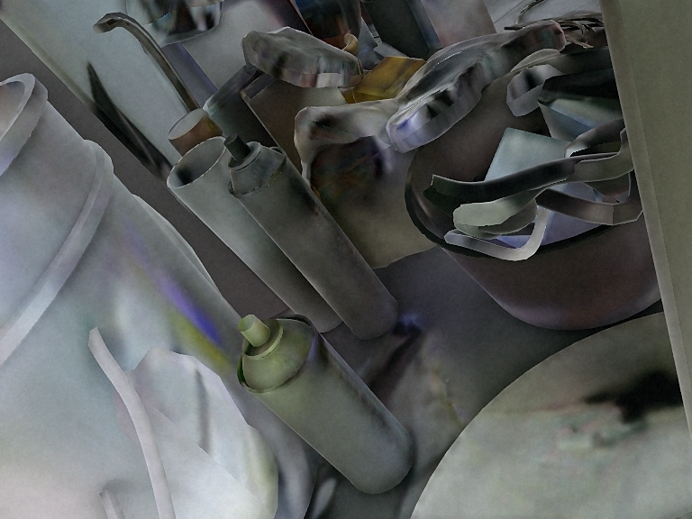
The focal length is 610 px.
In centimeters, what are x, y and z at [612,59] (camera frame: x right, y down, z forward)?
(3.5, -2.6, 7.9)

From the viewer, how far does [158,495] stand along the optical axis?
0.327m

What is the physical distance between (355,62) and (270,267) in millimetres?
271

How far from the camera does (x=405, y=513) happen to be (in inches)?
18.25

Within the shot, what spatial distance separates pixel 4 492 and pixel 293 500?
229mm

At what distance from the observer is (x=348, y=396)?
1.393 ft

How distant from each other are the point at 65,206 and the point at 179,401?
138 millimetres

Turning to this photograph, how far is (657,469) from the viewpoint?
13.72 inches

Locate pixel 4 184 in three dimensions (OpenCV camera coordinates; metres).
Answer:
(-0.176, -0.039, 0.312)

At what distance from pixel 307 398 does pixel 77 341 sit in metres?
0.147

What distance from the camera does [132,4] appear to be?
0.709 meters

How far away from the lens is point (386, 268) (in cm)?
65.8

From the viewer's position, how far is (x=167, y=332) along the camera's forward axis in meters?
0.395

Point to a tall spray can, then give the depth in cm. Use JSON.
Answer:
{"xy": [316, 369], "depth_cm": 39.9}

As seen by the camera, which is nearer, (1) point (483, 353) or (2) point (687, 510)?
(2) point (687, 510)

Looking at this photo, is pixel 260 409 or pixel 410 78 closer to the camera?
pixel 260 409

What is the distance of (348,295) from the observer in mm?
558

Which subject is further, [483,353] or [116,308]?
[483,353]
